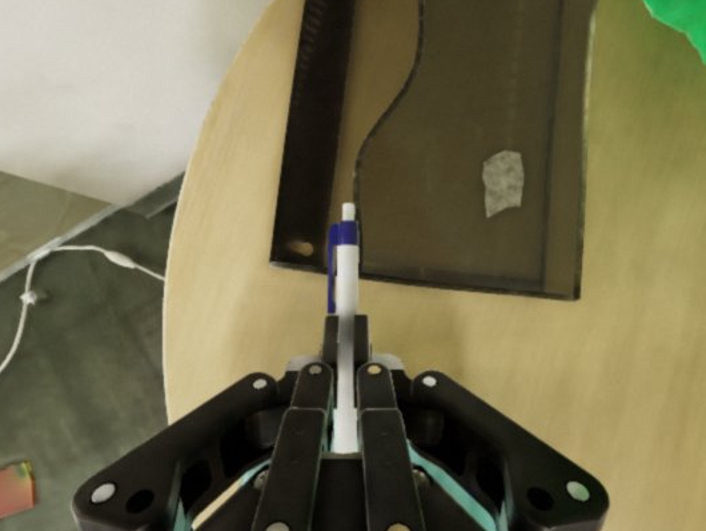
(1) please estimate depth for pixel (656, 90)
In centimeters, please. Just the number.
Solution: 30.0
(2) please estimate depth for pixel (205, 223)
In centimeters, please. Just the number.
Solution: 30.5
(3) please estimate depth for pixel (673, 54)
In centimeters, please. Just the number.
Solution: 30.1
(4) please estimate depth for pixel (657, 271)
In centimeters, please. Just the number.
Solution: 29.7
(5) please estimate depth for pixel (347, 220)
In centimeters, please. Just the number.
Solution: 17.8
